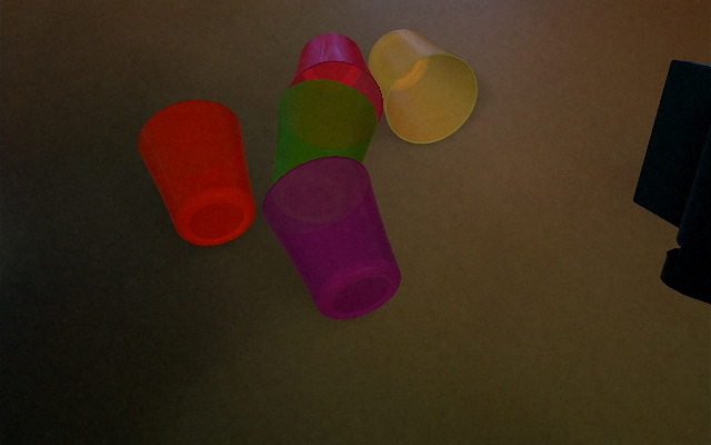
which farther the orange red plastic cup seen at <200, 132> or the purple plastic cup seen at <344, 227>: orange red plastic cup
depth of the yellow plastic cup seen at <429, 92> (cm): 57.1
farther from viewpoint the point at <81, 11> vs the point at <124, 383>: point at <81, 11>
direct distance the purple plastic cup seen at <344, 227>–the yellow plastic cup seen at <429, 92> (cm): 22.1
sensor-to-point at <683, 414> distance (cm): 36.8
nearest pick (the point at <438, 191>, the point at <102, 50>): point at <438, 191>
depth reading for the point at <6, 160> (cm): 54.4
